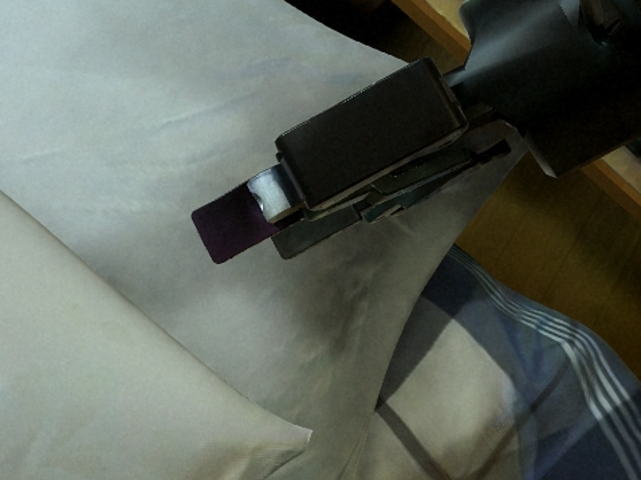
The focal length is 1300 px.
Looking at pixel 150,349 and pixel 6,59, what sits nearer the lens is pixel 150,349.
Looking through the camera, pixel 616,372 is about 885mm away.
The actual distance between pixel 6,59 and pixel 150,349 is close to 236mm.
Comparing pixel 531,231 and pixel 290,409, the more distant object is pixel 531,231.
